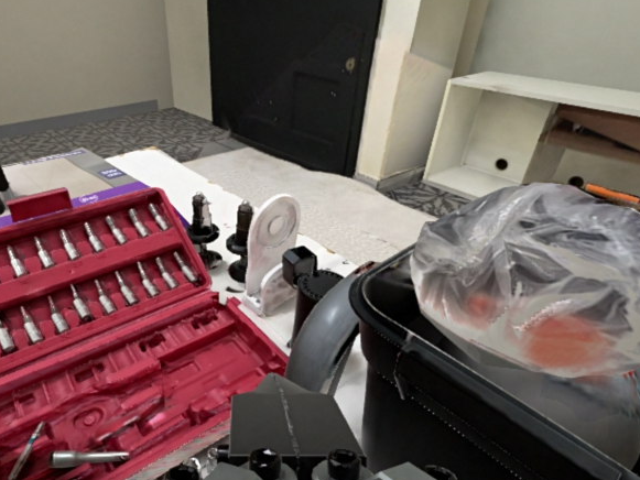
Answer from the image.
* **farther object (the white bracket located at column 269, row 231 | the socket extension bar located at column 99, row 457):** The white bracket.
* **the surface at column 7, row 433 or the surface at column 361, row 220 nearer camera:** The surface at column 7, row 433.
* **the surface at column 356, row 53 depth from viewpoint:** 180.8 cm.
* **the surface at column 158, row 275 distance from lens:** 37.8 cm.
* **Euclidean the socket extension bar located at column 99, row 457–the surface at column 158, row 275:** 18.1 cm.
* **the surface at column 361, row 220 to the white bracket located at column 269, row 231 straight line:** 129.6 cm.
